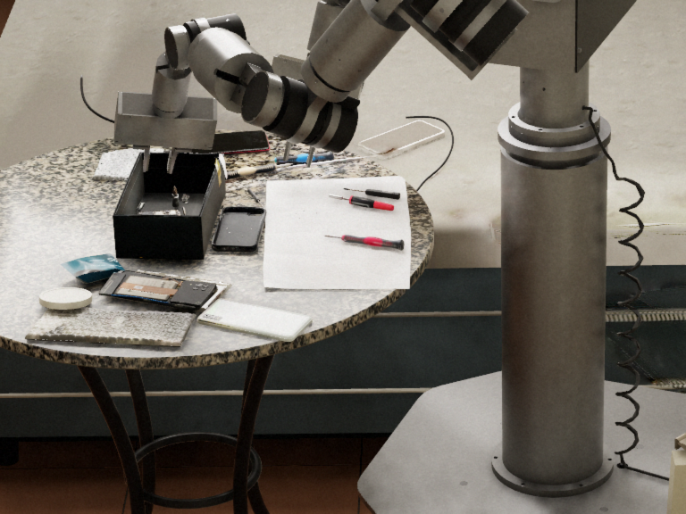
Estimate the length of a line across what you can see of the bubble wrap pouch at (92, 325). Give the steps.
Physical size ≈ 22.4 cm
Edge pixels: (35, 322), (188, 330)
Size in the image = √((188 - 35)² + (330 - 322)²) = 153 px
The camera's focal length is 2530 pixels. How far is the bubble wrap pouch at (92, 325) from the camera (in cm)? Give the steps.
Depth = focal length × physical size / size in the image = 2530 × 22.4 / 153 = 370.4 cm
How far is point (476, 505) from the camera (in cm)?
389.4
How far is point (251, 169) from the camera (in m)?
4.095
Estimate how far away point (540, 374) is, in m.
3.832
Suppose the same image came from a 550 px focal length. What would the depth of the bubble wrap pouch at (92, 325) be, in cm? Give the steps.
Depth = focal length × physical size / size in the image = 550 × 22.4 / 153 = 80.5 cm
